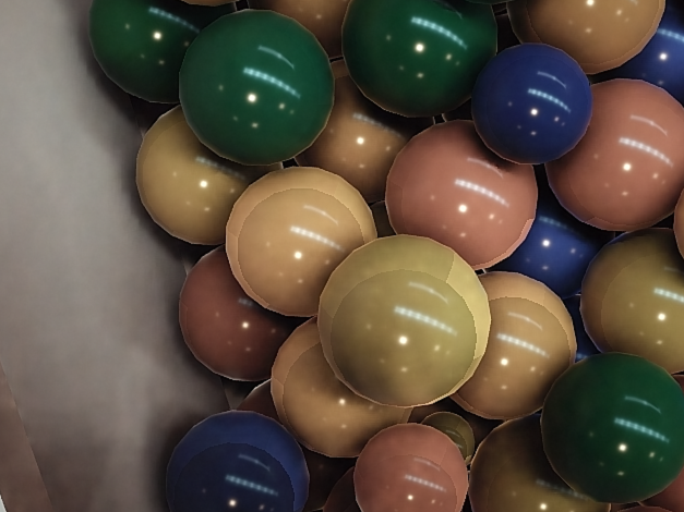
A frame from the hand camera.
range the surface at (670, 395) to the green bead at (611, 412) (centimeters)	0.7
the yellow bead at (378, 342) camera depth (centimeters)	11.8
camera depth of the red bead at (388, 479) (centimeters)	12.7
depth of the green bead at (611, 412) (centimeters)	12.2
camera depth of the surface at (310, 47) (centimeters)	12.8
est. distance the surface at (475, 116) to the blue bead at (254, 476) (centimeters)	4.6
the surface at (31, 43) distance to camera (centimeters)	13.1
